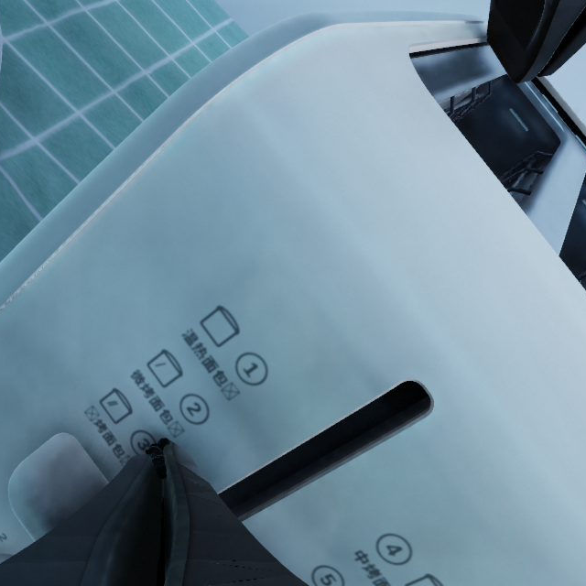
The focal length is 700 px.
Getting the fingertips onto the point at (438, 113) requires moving 4.5 centimetres to the right, 6.6 centimetres up and 1.8 centimetres forward.
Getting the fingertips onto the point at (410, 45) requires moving 4.4 centimetres to the right, 7.9 centimetres up and 3.7 centimetres forward.
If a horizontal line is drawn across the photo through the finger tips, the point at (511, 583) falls below it.
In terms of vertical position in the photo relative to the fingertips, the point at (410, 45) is further up.
